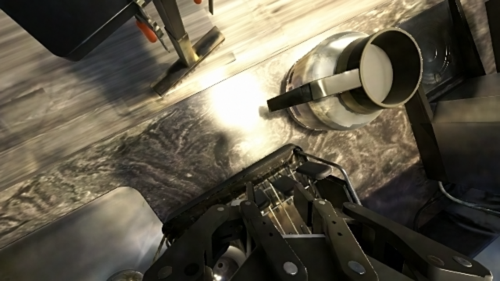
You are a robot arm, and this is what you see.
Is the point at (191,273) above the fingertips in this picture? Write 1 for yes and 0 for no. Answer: 0
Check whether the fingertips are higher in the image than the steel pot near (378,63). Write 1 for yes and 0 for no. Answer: 0
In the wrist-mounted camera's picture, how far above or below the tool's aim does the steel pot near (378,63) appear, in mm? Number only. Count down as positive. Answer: -174
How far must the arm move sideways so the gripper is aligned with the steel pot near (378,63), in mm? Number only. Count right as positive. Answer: 217
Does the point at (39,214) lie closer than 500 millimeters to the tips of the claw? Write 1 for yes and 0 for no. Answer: 1
